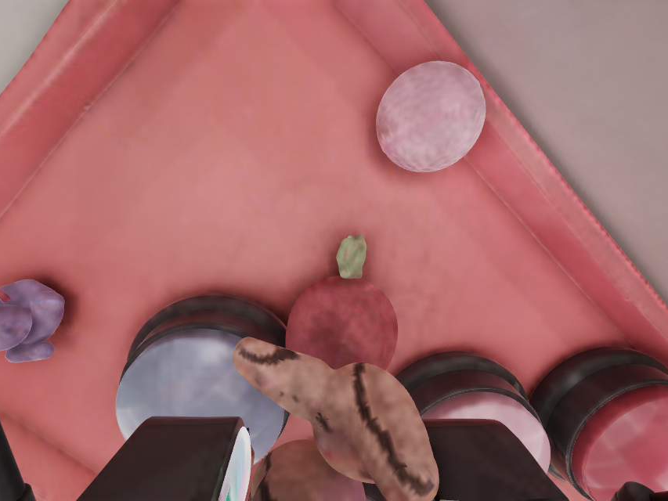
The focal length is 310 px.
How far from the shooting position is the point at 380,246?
0.527 feet

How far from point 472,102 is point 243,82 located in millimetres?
96

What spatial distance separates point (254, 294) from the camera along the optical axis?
0.157 m

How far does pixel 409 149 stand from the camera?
0.396 ft

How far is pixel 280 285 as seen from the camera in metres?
0.158

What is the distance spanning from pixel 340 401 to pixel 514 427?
0.115m

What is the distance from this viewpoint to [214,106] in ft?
0.449

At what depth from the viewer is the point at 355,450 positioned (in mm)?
71

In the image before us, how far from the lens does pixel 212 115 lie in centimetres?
13.7

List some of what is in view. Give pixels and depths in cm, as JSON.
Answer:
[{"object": "pink ball", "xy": [436, 109], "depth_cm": 11.1}, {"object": "orange tiger plush toy", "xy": [382, 445], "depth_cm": 6.3}, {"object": "purple toy animal", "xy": [21, 331], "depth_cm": 11.8}]

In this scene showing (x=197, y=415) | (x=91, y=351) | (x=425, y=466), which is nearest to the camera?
(x=425, y=466)

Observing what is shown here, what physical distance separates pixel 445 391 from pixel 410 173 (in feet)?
0.353

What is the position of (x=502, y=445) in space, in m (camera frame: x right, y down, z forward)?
(0.040, 0.046, 0.077)

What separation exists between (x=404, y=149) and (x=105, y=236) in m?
0.143

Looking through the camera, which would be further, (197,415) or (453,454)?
(197,415)

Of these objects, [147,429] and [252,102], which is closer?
[147,429]

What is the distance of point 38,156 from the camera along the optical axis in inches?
5.07

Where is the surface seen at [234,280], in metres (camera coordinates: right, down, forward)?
(-0.052, 0.015, 0.154)
